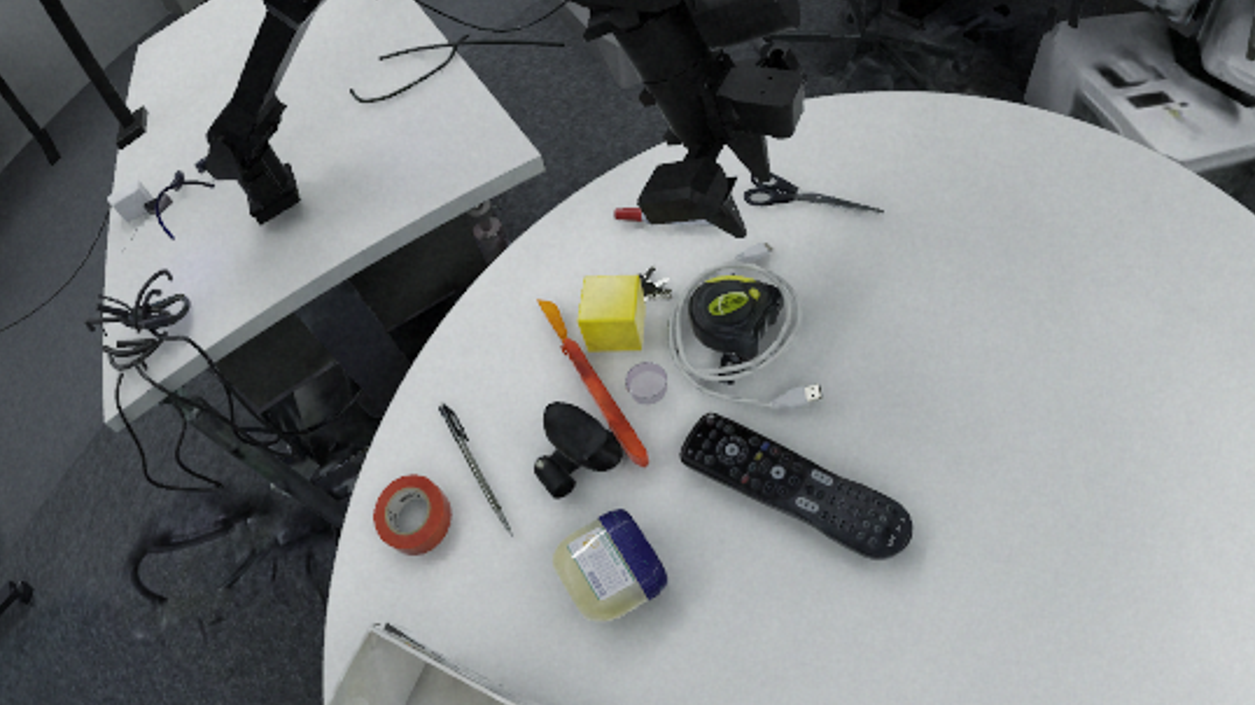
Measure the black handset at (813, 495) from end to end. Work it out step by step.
True size ≈ 19.2 cm
Edges: (688, 432), (909, 543)
Size in pixels = sqrt((909 - 688)^2 + (543 - 432)^2) = 247 px
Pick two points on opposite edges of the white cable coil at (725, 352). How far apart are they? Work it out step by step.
True size ≈ 11.5 cm
Edges: (681, 375), (802, 314)
Size in pixels = sqrt((802 - 681)^2 + (375 - 314)^2) = 136 px
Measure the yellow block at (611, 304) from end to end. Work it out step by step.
True size ≈ 6.8 cm
Edges: (611, 275), (611, 352)
Size in pixels = 352 - 275 = 77 px
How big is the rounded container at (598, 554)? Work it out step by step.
True size ≈ 7.1 cm
Edges: (583, 525), (633, 609)
Size in pixels = sqrt((633 - 583)^2 + (609 - 525)^2) = 98 px
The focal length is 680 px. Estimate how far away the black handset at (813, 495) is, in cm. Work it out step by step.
Distance = focal length * true size / size in pixels = 680 * 19.2 / 247 = 52.9 cm
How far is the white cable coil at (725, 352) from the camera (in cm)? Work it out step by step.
Distance = focal length * true size / size in pixels = 680 * 11.5 / 136 = 57.5 cm
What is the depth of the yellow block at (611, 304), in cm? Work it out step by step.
Distance = focal length * true size / size in pixels = 680 * 6.8 / 77 = 60.1 cm
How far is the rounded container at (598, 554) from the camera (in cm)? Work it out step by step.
Distance = focal length * true size / size in pixels = 680 * 7.1 / 98 = 49.3 cm
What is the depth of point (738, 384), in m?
0.583
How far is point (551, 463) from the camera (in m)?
0.535
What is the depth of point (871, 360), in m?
0.584
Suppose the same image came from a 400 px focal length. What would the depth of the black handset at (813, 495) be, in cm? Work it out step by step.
Distance = focal length * true size / size in pixels = 400 * 19.2 / 247 = 31.1 cm
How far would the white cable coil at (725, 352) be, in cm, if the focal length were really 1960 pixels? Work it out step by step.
Distance = focal length * true size / size in pixels = 1960 * 11.5 / 136 = 165.7 cm
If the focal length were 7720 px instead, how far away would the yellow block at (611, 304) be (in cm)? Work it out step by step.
Distance = focal length * true size / size in pixels = 7720 * 6.8 / 77 = 681.8 cm
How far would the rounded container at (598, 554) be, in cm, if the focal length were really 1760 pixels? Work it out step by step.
Distance = focal length * true size / size in pixels = 1760 * 7.1 / 98 = 127.5 cm
